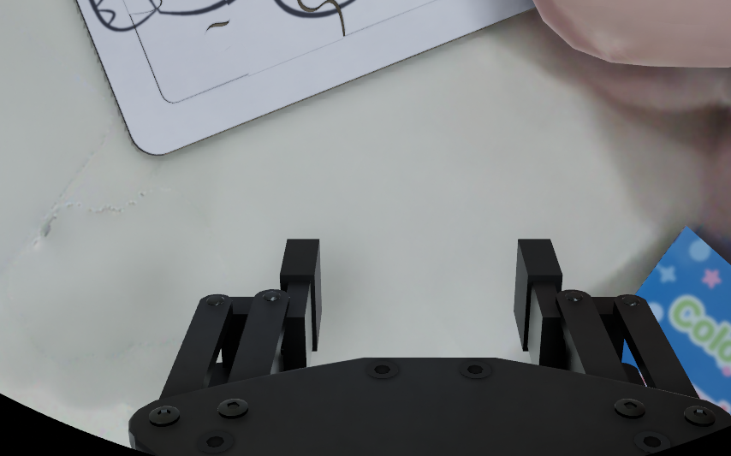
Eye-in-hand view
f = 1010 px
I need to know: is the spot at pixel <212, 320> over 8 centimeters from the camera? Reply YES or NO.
YES
